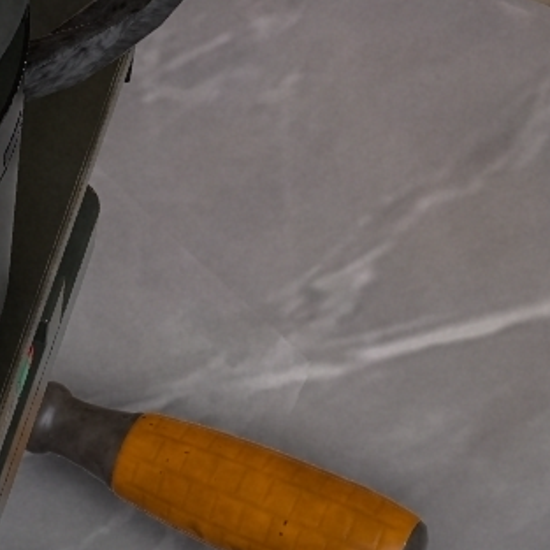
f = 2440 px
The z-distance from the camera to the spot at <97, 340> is 53.8cm.
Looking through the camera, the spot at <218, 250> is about 55.2cm away.
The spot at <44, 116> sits 28.8cm from the camera.
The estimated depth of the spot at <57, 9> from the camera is 29.6cm.
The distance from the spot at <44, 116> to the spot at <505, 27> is 31.6cm.
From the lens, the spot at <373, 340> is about 54.2cm away.
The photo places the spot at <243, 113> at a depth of 57.2cm.
